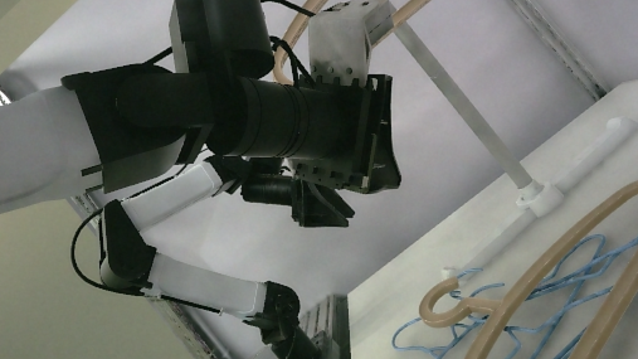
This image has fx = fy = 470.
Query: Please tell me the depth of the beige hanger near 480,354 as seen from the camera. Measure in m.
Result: 0.459
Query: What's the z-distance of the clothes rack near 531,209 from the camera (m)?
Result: 0.709
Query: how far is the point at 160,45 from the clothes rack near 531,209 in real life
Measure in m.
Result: 0.862
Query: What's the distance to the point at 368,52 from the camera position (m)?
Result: 0.370
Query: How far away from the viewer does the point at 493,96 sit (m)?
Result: 1.067
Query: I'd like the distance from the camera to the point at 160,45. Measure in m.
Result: 1.092
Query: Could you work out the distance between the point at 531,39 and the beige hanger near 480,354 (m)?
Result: 0.818
